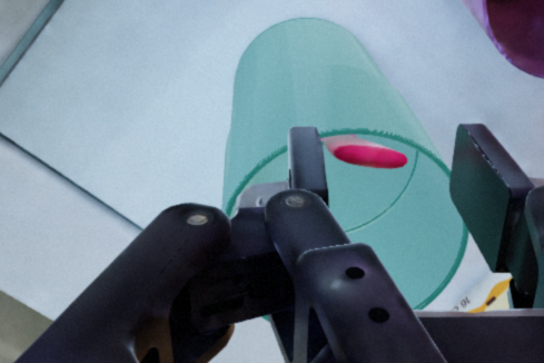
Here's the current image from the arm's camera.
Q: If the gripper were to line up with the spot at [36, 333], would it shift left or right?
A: Left.
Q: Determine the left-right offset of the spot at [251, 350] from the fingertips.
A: Left by 4.1 centimeters.
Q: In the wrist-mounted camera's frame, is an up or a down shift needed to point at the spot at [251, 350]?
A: Down.
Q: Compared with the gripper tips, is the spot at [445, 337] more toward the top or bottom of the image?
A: Bottom.
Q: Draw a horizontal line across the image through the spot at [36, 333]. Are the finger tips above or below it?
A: Above.
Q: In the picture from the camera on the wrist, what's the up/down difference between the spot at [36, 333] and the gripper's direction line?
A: Down by 23.8 centimeters.
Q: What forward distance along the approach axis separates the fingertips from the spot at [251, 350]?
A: ~15.7 centimeters.
